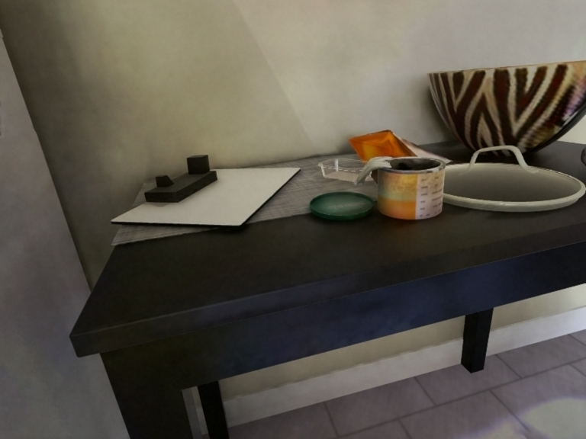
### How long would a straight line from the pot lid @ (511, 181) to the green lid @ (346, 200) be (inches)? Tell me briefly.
8.5 inches

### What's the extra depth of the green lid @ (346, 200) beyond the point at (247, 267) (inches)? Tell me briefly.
5.9 inches farther.

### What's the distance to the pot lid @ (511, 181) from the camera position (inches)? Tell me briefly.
It's 18.2 inches away.

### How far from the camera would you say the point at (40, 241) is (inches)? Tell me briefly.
About 19.5 inches.

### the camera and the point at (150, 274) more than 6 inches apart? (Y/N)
Y

